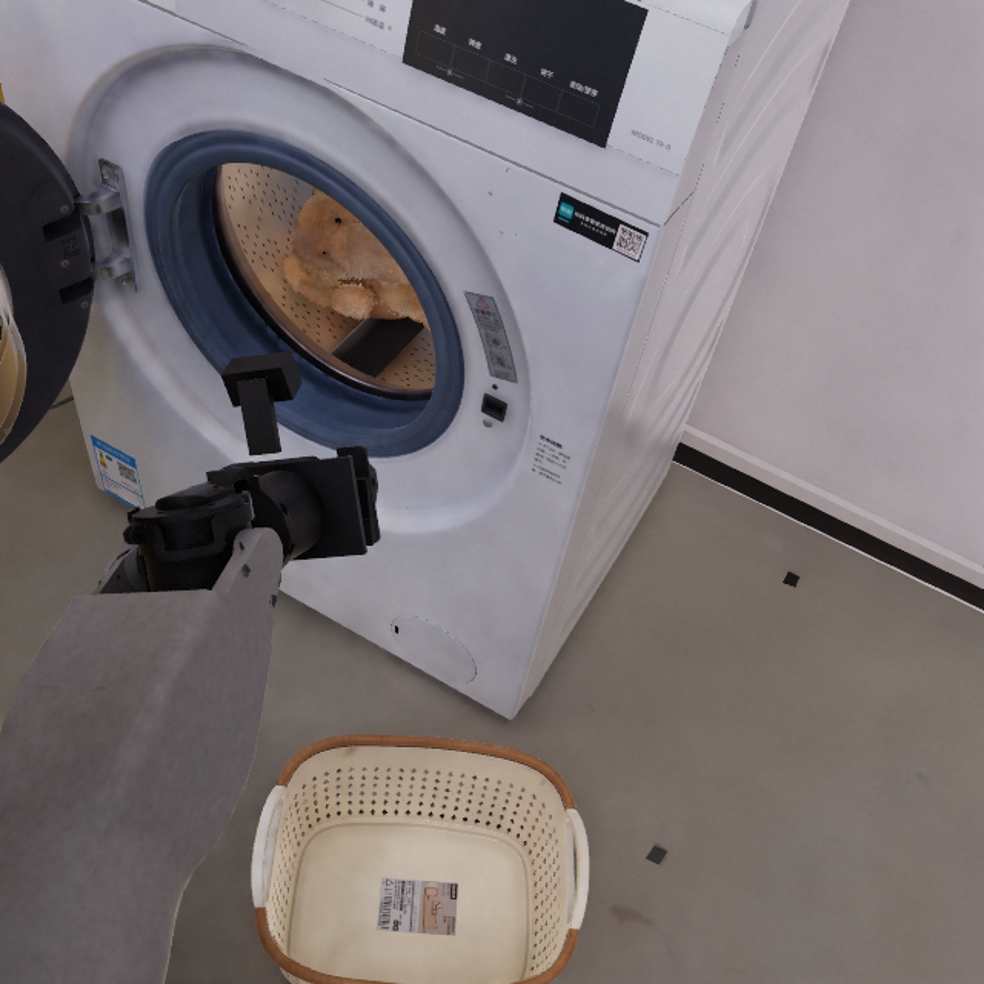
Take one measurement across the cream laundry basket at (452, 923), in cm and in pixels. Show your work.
Physical size ≈ 30.2 cm
Edge pixels: (252, 859), (588, 859)
Size in the image = 588 - 252 = 336 px
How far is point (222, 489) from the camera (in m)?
0.614
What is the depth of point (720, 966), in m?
1.130
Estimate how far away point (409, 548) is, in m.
1.104
